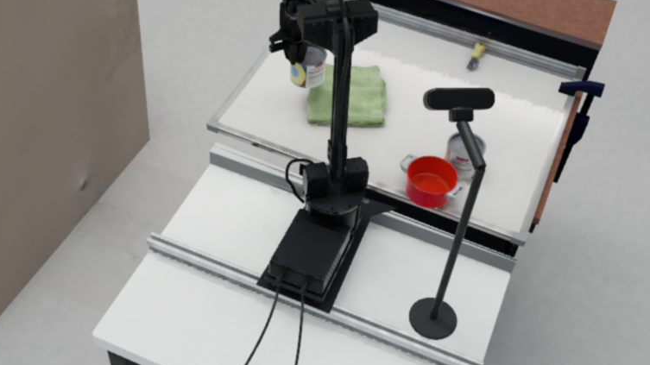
(1) From pixel 386,183, how far is the grey topped can seen at 303,74 in meters? Return JSON.
Solution: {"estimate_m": 0.25}
(2) What's the z-distance of pixel 386,183 from the camera in meters? Return JSON.
Solution: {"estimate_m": 1.47}
(3) How far is pixel 437,334 to the red pot seen at 438,189 in meters? Return JSON.
Solution: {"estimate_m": 0.28}
(4) How far does pixel 558,6 sit from pixel 530,177 in meters? Return JSON.
Solution: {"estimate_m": 0.41}
